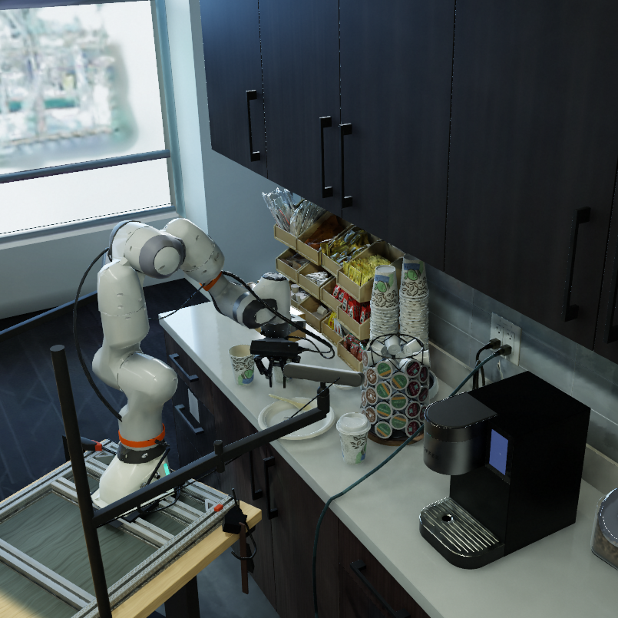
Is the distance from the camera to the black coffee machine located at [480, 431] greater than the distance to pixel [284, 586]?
no
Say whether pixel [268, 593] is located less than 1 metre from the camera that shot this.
no
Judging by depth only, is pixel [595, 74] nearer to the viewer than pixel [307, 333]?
yes
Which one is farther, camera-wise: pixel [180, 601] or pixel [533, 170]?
pixel [180, 601]
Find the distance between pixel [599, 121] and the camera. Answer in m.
1.39 metres
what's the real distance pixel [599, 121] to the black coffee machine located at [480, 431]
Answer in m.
0.74 metres
